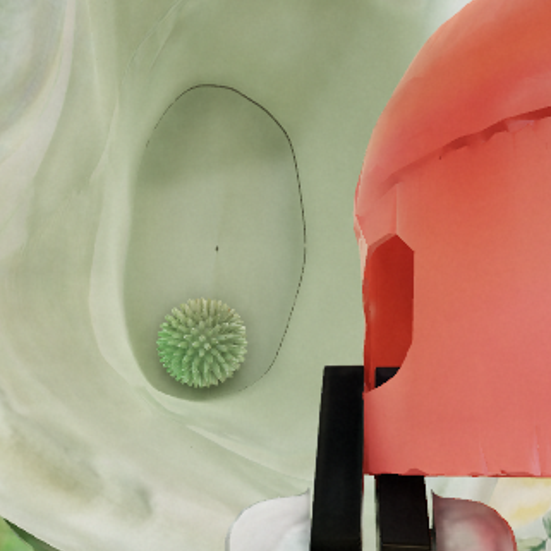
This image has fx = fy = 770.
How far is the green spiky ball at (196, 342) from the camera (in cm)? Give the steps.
Real size ≈ 4.4 cm
Edges: (158, 335), (246, 351)
Size in pixels = √((246 - 158)² + (351 - 335)²) = 89 px
Distance = focal length · real size / size in pixels = 770 · 4.4 / 89 = 38.1 cm
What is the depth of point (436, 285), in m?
0.101
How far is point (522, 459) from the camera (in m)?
0.085
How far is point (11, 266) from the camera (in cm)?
21.0
